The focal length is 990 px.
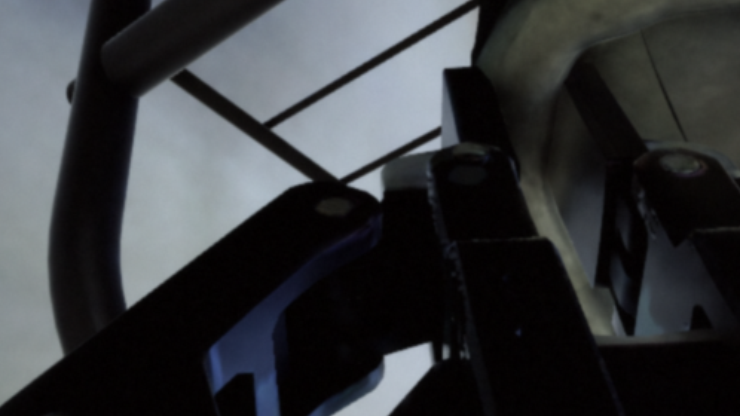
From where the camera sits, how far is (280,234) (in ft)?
0.385

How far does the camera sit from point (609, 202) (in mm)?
139

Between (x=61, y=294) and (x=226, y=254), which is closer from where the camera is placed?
(x=226, y=254)

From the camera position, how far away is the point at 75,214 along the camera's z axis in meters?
0.195

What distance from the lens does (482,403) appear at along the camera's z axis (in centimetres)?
8.6

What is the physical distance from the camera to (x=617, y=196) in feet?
0.456

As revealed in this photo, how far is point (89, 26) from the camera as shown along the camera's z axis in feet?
0.752

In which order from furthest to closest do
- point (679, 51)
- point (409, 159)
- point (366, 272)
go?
point (679, 51)
point (409, 159)
point (366, 272)

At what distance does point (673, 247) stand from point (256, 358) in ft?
0.159

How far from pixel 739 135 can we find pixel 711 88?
0.051ft

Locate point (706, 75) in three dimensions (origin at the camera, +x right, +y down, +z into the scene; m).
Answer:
(0.058, -0.023, 0.174)

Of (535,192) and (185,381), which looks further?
(535,192)

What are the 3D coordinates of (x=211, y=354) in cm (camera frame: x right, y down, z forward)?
(-1.6, 1.5, 10.1)

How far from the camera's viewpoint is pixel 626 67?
170mm

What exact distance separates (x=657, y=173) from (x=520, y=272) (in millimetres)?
35

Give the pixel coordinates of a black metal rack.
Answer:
(182, 23)

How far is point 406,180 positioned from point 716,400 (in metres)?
0.058

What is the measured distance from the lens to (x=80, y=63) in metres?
0.223
